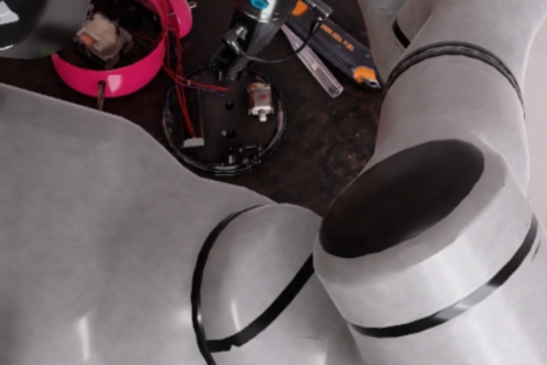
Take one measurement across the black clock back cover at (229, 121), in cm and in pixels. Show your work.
Actual span ~ 11.8 cm
Opposite edges: (168, 91), (280, 146)
Span in the image = sqrt((280 - 168)**2 + (146 - 91)**2) = 125 px
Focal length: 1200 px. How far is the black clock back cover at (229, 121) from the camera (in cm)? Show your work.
Depth = focal length * actual span / span in the image = 1200 * 11.8 / 125 = 113.3 cm
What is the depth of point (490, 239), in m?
0.408
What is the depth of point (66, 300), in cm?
47.7
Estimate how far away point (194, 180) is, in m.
0.525
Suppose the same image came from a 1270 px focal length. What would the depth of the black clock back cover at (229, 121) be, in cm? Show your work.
Depth = focal length * actual span / span in the image = 1270 * 11.8 / 125 = 119.9 cm
